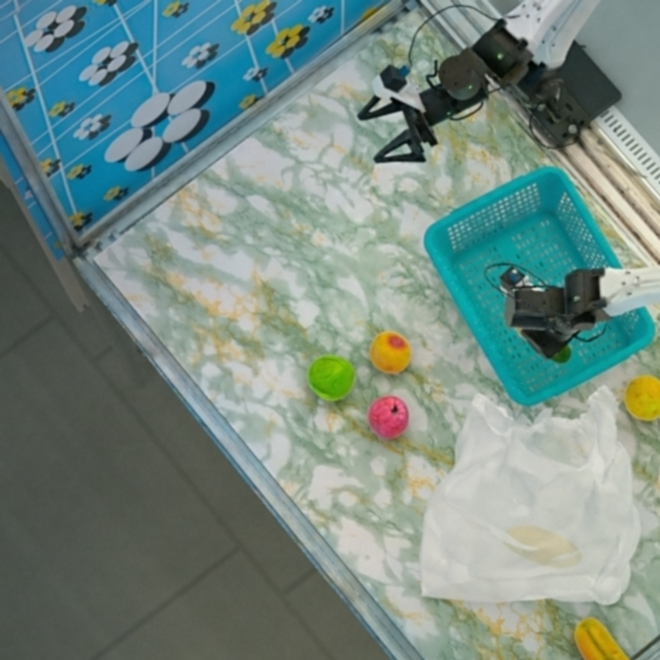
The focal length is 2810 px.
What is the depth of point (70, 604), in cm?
531.9
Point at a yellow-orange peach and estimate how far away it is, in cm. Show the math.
Location: (391, 357)
Endpoints: (375, 337), (405, 367)
Size in pixels = √((405 - 375)² + (367 - 337)²) = 42 px
Actual size ≈ 7.0 cm
Distance from the camera = focal length · actual size / size in pixels = 2810 · 7.0 / 42 = 468.3 cm
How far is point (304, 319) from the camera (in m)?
4.651
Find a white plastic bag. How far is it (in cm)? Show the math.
Location: (513, 496)
Endpoints: (433, 492), (632, 495)
Size in pixels = √((632 - 433)² + (495 - 492)²) = 199 px
Actual size ≈ 33.0 cm
Distance from the camera = focal length · actual size / size in pixels = 2810 · 33.0 / 199 = 466.0 cm
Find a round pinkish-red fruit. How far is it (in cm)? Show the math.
Location: (386, 415)
Endpoints: (388, 395), (388, 439)
Size in pixels = 439 - 395 = 44 px
Actual size ≈ 7.0 cm
Distance from the camera = focal length · actual size / size in pixels = 2810 · 7.0 / 44 = 447.0 cm
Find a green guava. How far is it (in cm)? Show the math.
Location: (339, 377)
Endpoints: (307, 377), (354, 377)
Size in pixels = 354 - 307 = 47 px
Actual size ≈ 7.7 cm
Distance from the camera = focal length · actual size / size in pixels = 2810 · 7.7 / 47 = 460.4 cm
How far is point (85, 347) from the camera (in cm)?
545.5
